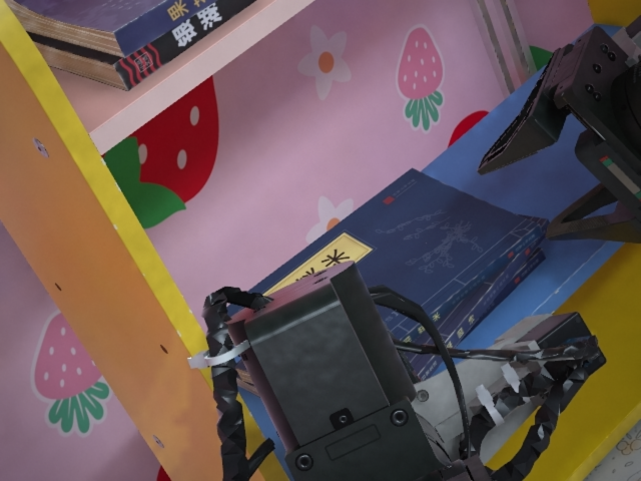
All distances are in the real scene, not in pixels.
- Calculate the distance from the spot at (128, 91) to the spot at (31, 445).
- 41.9 cm
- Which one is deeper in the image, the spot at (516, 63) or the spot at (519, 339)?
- the spot at (516, 63)
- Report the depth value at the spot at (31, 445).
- 89.8 cm
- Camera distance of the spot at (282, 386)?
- 44.0 cm
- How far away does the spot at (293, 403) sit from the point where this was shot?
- 44.1 cm
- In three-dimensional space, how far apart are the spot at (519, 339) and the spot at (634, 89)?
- 14.8 cm
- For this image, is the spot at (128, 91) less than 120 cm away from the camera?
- yes
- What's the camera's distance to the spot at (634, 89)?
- 62.8 cm
